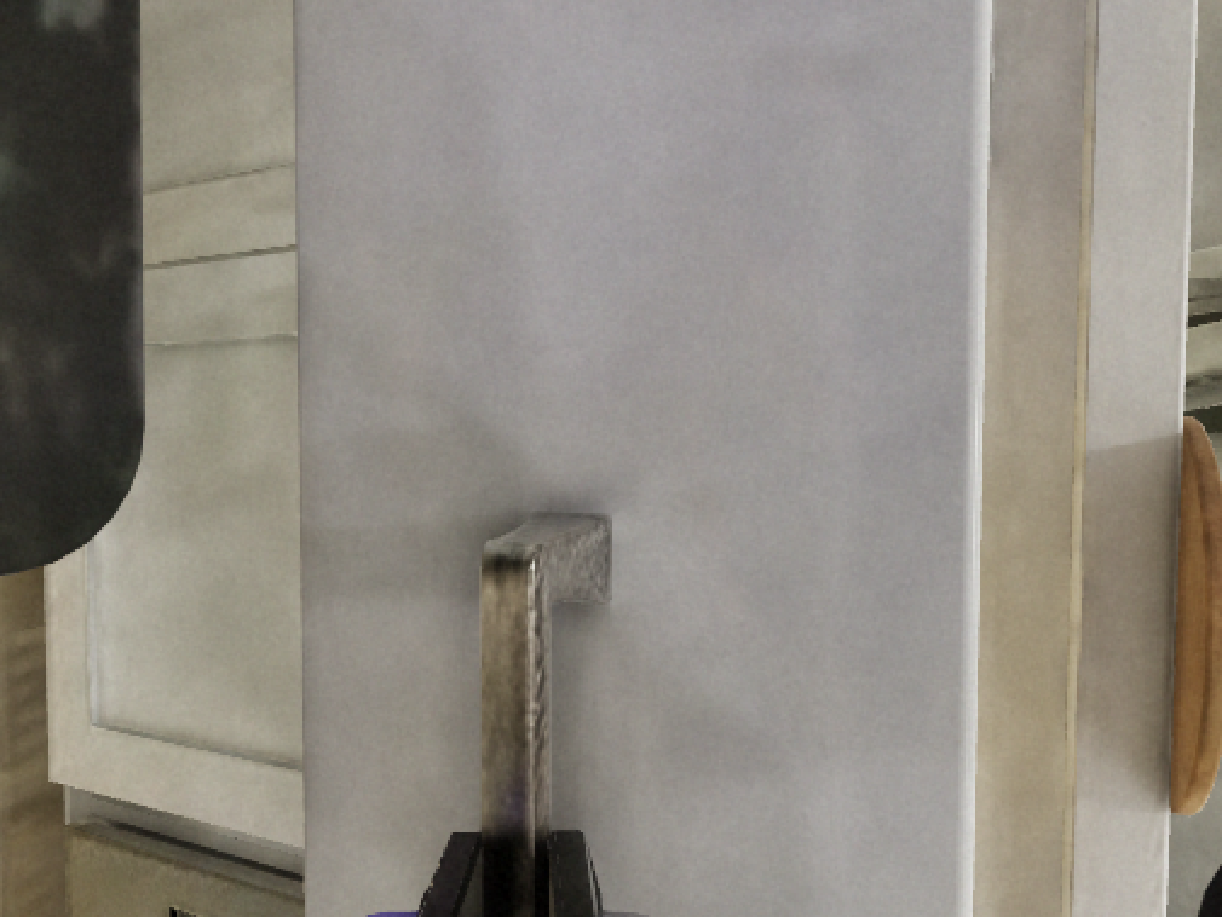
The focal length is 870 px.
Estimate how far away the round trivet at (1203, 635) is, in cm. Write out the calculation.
Real size ≈ 15.3 cm
Edges: (1198, 810), (1210, 443)
Apparent size = √((1210 − 1198)² + (810 − 443)²) = 367 px
Depth = focal length × real size ÷ apparent size = 870 × 15.3 ÷ 367 = 36.3 cm
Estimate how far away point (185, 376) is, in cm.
69.5
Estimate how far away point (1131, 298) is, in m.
0.39
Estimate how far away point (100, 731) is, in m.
0.75
